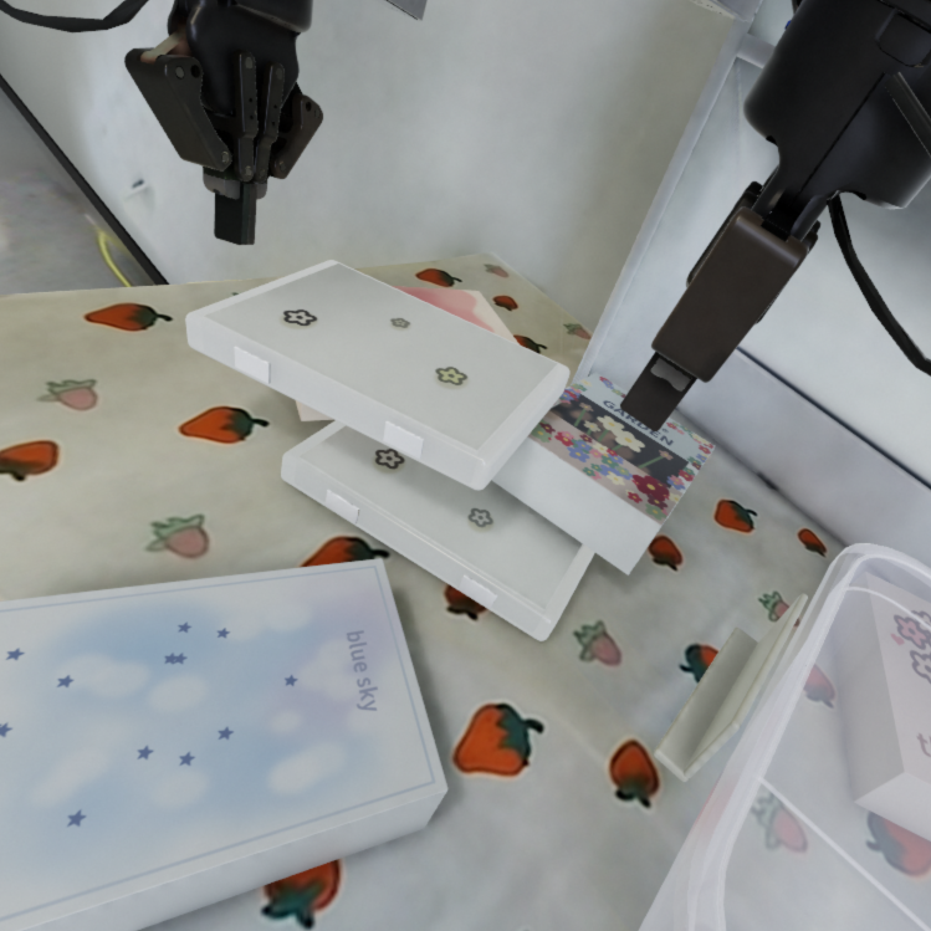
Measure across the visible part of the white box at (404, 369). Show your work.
Real size ≈ 20.2 cm
Edge pixels: (246, 290), (529, 432)
Size in the image = √((529 - 246)² + (432 - 290)²) = 317 px
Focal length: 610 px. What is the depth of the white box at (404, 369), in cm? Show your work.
Distance = focal length · real size / size in the image = 610 · 20.2 / 317 = 38.9 cm
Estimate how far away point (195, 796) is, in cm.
21.8
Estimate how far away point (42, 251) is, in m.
1.593
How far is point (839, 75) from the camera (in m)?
0.196
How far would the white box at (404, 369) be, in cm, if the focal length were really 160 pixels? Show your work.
Distance = focal length · real size / size in the image = 160 · 20.2 / 317 = 10.2 cm
